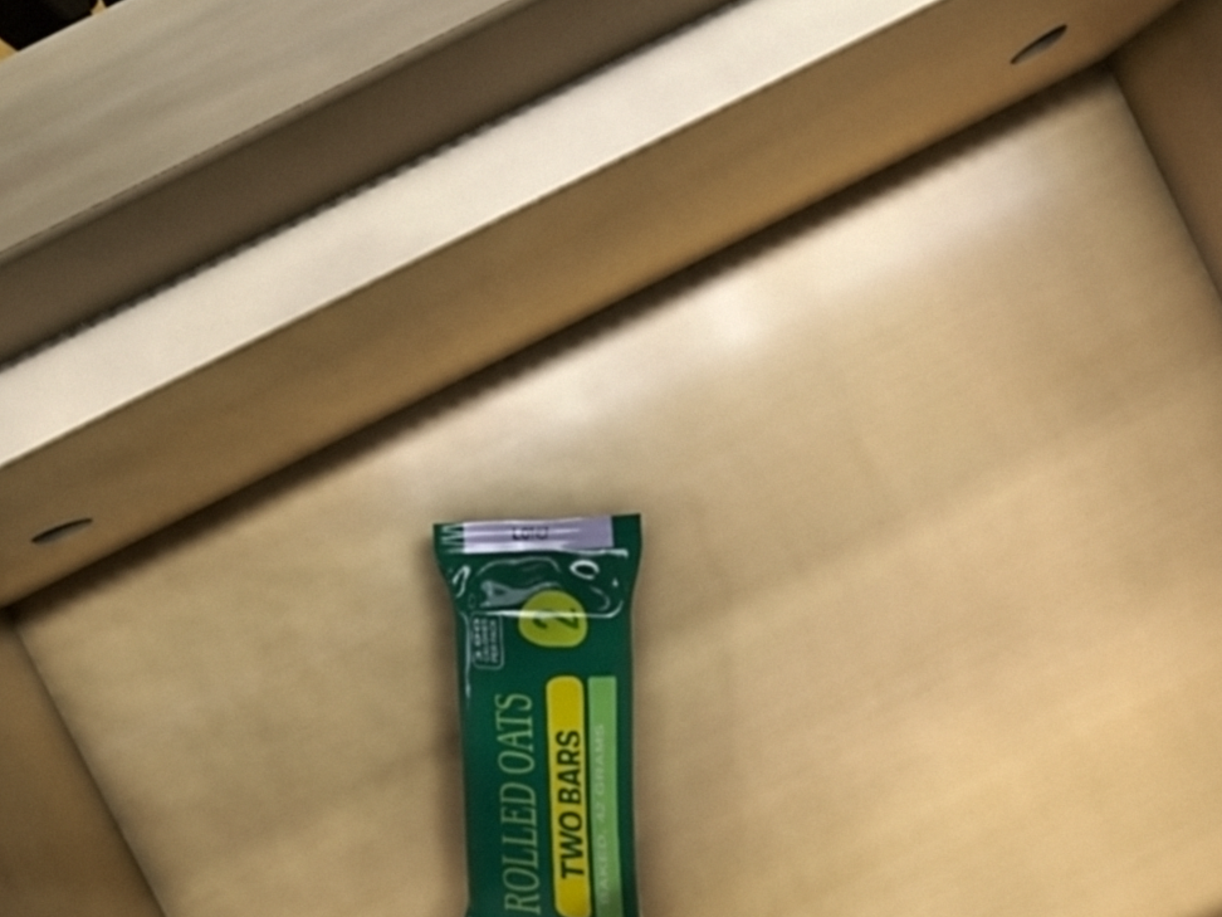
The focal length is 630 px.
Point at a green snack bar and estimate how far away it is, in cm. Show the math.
Pixel: (581, 876)
Edge pixels: (461, 769), (633, 763)
Size in pixels = √((633 - 461)² + (769 - 763)²) = 172 px
Actual size ≈ 4.3 cm
Distance = focal length × actual size / size in pixels = 630 × 4.3 / 172 = 15.8 cm
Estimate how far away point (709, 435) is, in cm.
17.5
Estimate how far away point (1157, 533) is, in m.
0.177
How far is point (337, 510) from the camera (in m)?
0.173
